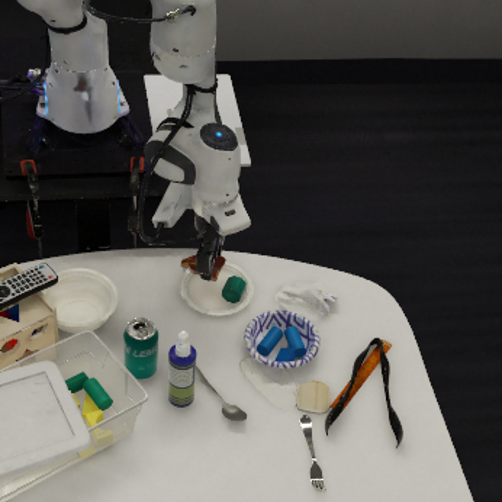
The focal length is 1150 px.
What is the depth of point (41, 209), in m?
3.492
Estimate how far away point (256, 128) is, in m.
3.881
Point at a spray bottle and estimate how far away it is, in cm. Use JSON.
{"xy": [177, 367], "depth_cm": 209.9}
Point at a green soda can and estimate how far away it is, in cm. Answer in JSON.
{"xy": [141, 363], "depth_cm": 217.4}
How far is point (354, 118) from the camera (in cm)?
399.7
